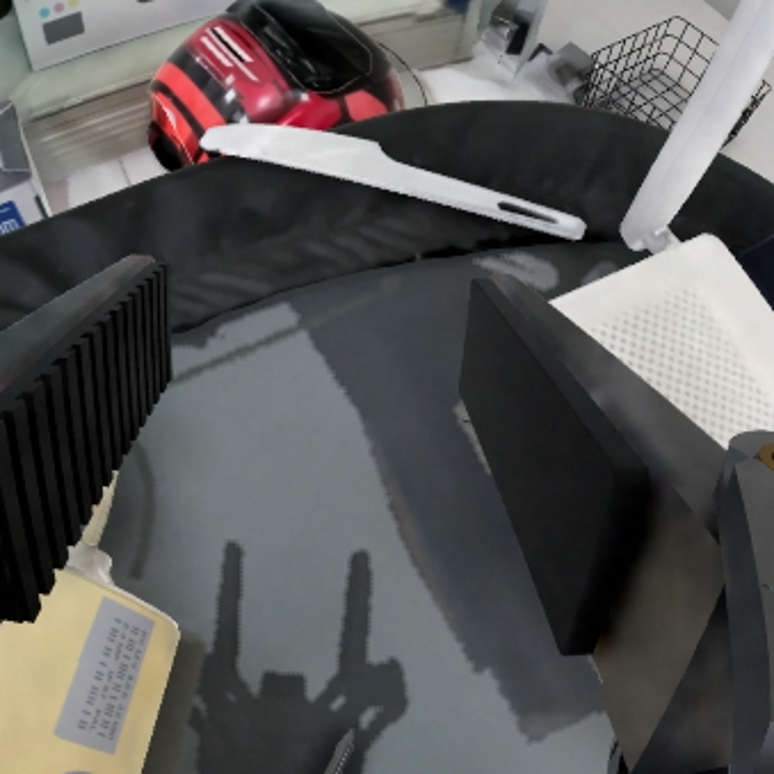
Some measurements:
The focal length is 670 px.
(1) Is the spot at (x=277, y=727) on the left or right of the gripper as seen in the photo?
Solution: left
(2) Is the spot at (x=446, y=261) on the left or right of the gripper as seen in the photo?
Solution: right
(3) Is the spot at (x=197, y=706) on the left or right of the gripper as seen in the photo?
Solution: left
(4) fingertips—the white spatula near (x=320, y=156) distance (m)? Number only.
Solution: 0.156
(5) The spot at (x=446, y=261): still ahead of the fingertips after they advance 0.05 metres in the direction they face?
Solution: yep
(6) Is the spot at (x=197, y=706) beyond where the jaws end up after a 0.04 metres advance along their pointing direction?
Solution: nope
